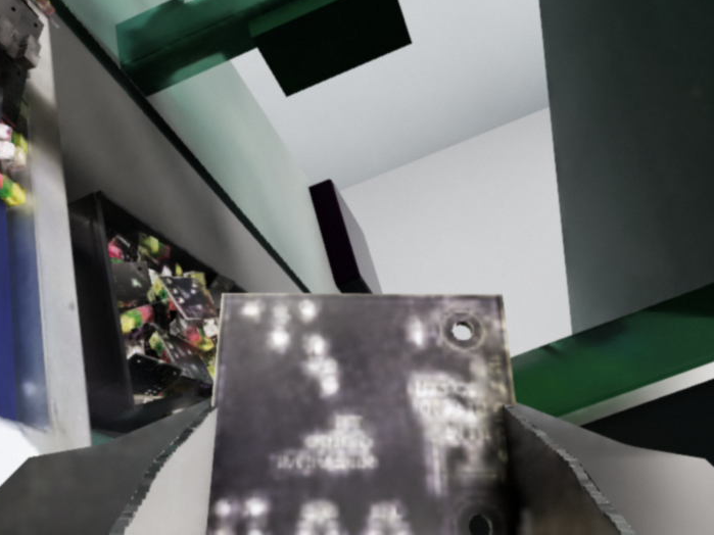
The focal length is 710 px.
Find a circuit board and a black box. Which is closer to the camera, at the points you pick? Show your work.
Circuit board: at (170, 353), depth ≈ 45.1 cm
Black box: at (361, 274), depth ≈ 131.6 cm
Depths: 45.1 < 131.6
Closer to the camera: circuit board
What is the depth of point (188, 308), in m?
0.478
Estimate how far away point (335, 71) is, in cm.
69.7
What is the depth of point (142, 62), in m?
0.657
